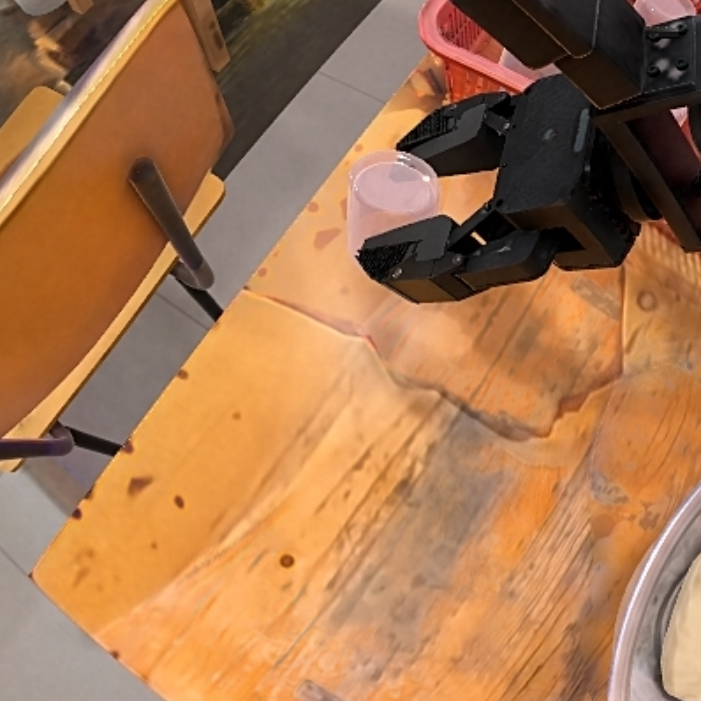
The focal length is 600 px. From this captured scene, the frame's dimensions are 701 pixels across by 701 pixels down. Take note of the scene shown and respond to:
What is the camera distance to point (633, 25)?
0.176m

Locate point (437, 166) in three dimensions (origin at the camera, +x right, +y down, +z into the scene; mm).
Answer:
(54, -109, 346)

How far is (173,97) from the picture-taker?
0.356 metres

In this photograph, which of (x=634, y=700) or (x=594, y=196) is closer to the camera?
(x=594, y=196)

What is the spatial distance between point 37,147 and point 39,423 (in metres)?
0.429

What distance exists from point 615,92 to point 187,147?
12.45 inches

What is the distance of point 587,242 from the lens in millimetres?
246

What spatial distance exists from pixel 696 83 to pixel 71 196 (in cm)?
29.5

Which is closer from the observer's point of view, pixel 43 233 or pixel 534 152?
pixel 534 152

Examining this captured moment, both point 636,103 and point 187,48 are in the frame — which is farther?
point 187,48

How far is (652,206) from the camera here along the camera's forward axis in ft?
0.752

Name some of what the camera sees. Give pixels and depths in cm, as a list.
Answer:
- translucent cup (372, 189): 33.4 cm

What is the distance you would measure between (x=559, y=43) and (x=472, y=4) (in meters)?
0.030

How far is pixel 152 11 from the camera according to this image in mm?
293

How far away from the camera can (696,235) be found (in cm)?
23.6

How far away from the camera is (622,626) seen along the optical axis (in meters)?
0.284

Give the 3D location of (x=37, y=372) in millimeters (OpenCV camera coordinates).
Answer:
(-209, 17, 364)

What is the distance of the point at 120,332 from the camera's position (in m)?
0.623
